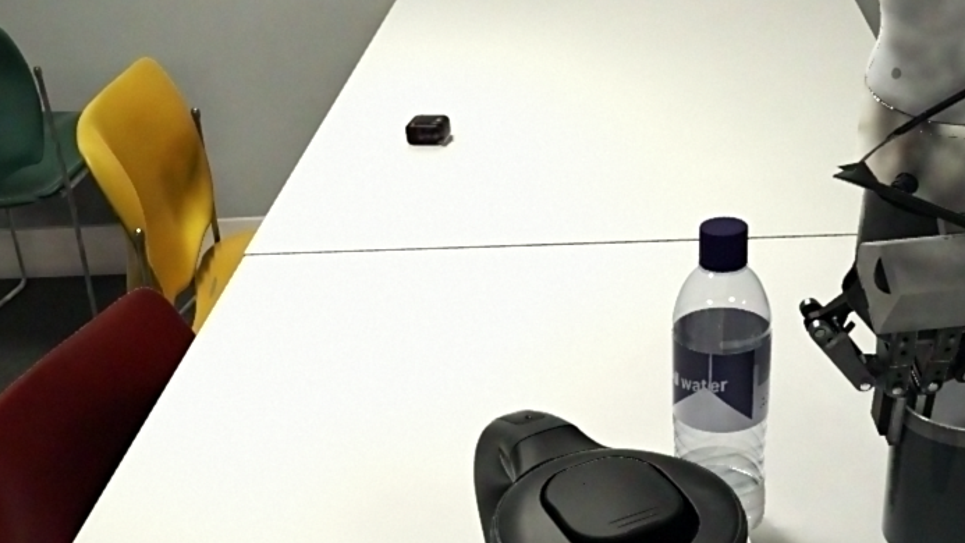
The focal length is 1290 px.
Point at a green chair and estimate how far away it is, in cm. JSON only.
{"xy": [13, 68], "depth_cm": 232.2}
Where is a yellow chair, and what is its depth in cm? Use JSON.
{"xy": [146, 137], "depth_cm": 190.6}
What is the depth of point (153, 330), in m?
1.244
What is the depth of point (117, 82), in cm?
188.5
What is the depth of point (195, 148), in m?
2.041
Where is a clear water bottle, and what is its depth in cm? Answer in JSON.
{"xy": [735, 414], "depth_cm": 81.6}
